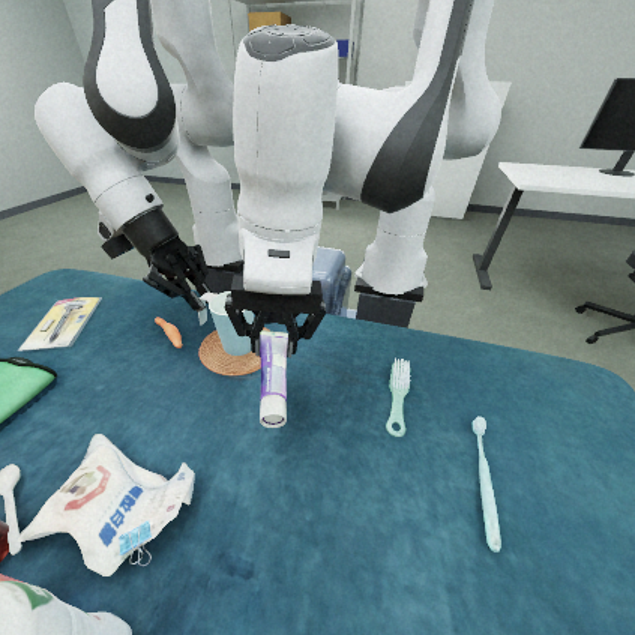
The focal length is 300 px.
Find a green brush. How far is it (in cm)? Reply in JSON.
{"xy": [403, 380], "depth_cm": 53.6}
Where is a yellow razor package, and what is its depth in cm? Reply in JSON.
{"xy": [51, 334], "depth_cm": 61.0}
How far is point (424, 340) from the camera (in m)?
0.632
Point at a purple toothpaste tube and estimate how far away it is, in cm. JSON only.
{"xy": [272, 373], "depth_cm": 41.5}
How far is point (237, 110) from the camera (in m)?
0.232
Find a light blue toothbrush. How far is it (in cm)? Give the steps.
Location: (488, 502)
Opposite edges: (478, 417), (495, 552)
Size in pixels = sqrt((495 - 478)^2 + (552 - 417)^2) = 136 px
True size ≈ 18.3 cm
Distance = focal length * true size / size in pixels = 300 * 18.3 / 136 = 40.4 cm
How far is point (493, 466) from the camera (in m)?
0.425
